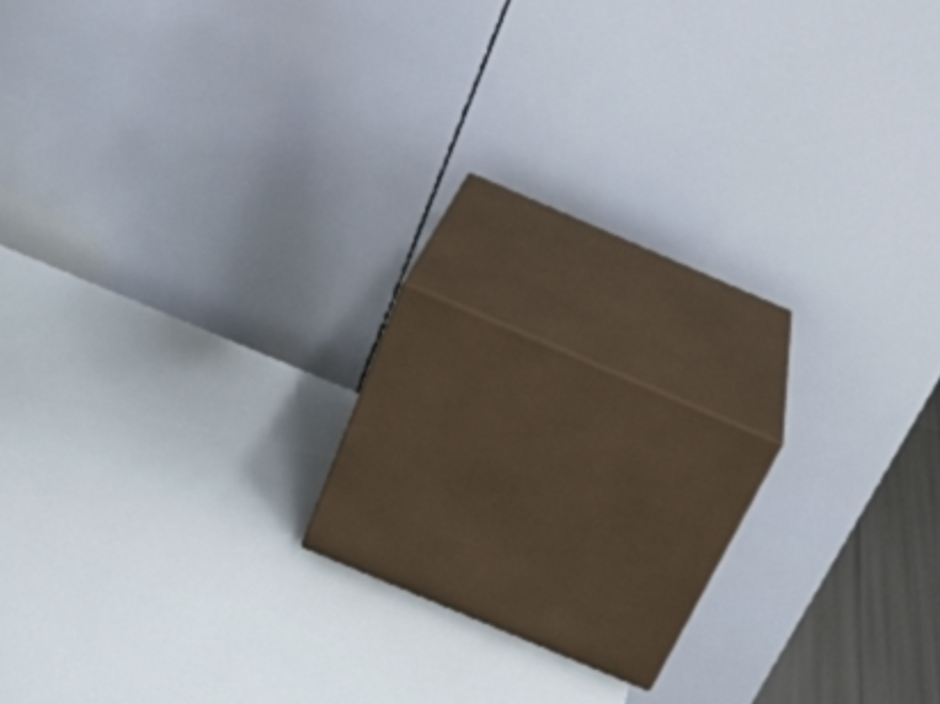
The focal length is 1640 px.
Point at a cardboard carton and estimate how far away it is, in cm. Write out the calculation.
Position in the image: (502, 430)
Edge pixels: (484, 623), (641, 246)
Apparent span = √((641 - 484)² + (623 - 246)²) = 408 px
Physical span ≈ 28.9 cm
Depth = focal length · physical span / apparent span = 1640 · 28.9 / 408 = 116.2 cm
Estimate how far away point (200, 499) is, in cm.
111.9
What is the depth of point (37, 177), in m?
1.33
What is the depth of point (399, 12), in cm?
123.4
